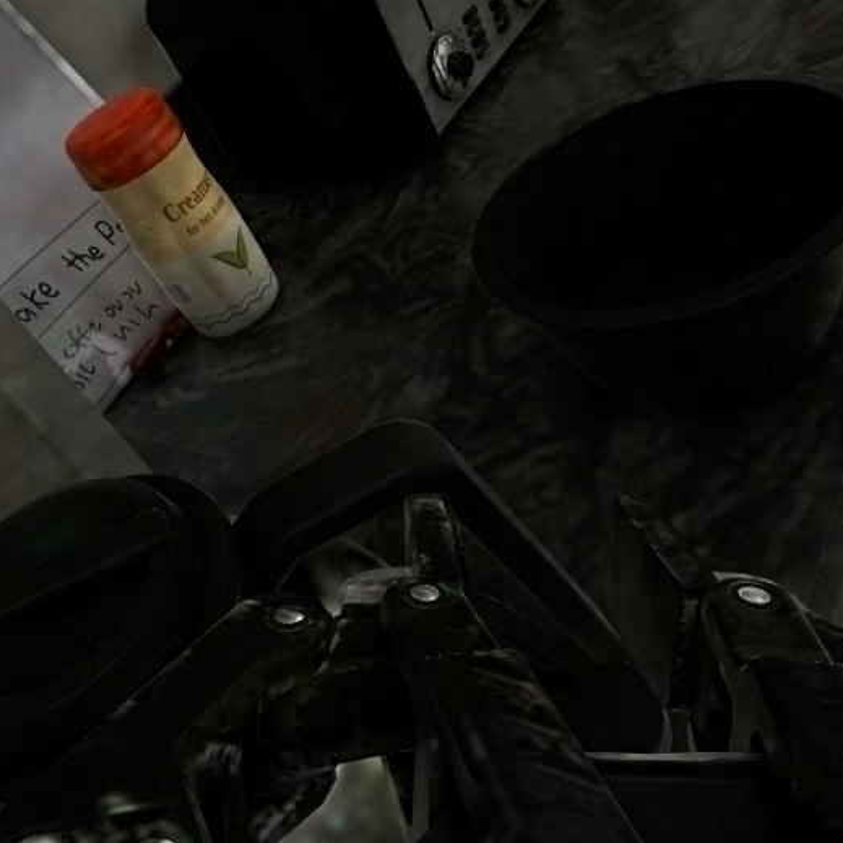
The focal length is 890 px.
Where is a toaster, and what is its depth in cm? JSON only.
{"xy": [351, 70], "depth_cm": 66.0}
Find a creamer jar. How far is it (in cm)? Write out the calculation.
Location: (220, 246)
Edge pixels: (146, 172), (250, 325)
Apparent size = √((250 − 146)² + (325 − 172)²) = 185 px
Actual size ≈ 13.4 cm
Distance = focal length × actual size / apparent size = 890 × 13.4 / 185 = 64.5 cm
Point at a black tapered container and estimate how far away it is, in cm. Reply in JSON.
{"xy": [645, 276], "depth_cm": 48.7}
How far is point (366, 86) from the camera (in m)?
0.668
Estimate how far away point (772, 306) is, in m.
0.352
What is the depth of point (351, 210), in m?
0.715
